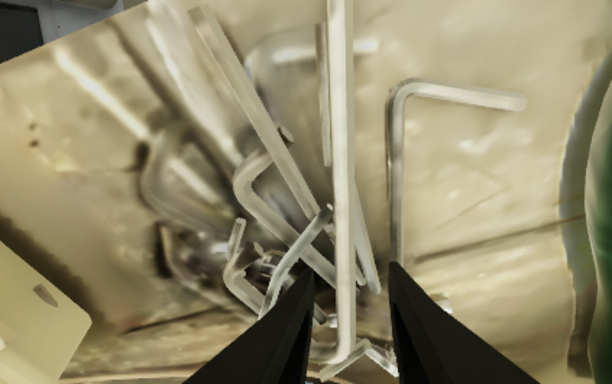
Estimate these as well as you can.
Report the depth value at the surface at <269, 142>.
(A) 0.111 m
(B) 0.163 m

A

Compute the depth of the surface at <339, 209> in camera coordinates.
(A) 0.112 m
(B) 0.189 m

A

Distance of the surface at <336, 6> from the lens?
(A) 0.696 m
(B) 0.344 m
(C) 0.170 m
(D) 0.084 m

D

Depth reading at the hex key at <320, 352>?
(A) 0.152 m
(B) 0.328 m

A

